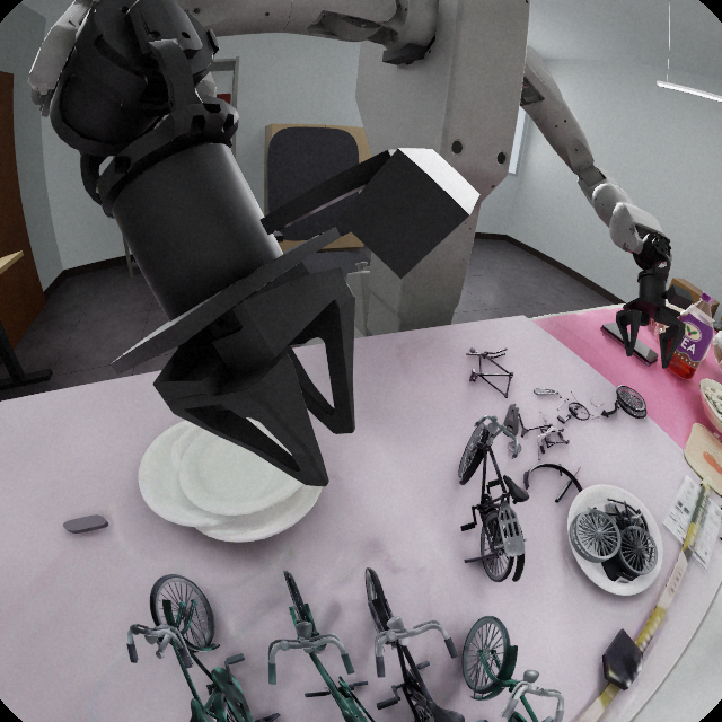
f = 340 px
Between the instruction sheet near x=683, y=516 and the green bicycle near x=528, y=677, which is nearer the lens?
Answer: I'd say the green bicycle.
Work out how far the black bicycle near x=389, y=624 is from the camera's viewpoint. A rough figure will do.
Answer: Looks like 0.15 metres.
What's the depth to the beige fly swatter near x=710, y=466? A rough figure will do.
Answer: I'd estimate 0.34 metres.
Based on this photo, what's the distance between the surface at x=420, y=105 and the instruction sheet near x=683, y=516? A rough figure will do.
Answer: Close to 0.79 metres.
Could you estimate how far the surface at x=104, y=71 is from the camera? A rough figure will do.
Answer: The camera is 0.06 metres from the surface at x=104, y=71.
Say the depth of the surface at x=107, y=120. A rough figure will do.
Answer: Somewhere near 0.09 metres.
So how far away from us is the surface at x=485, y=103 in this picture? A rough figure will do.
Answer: 0.46 metres, roughly.
